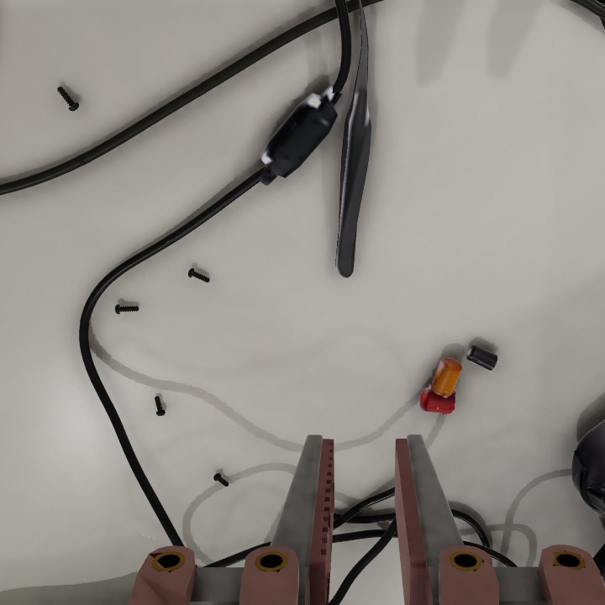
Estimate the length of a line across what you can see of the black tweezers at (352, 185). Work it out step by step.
Actual span ≈ 9.5 cm
Endpoints: (343, 277), (367, 35)
Span in pixels = √((367 - 343)² + (277 - 35)²) = 243 px
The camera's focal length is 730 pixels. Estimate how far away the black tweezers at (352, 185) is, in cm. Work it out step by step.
Depth = focal length × actual span / span in pixels = 730 × 9.5 / 243 = 28.5 cm
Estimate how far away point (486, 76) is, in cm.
27.4
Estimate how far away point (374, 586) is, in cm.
38.6
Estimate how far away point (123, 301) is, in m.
0.30
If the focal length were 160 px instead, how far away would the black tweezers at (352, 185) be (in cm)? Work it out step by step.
Depth = focal length × actual span / span in pixels = 160 × 9.5 / 243 = 6.3 cm
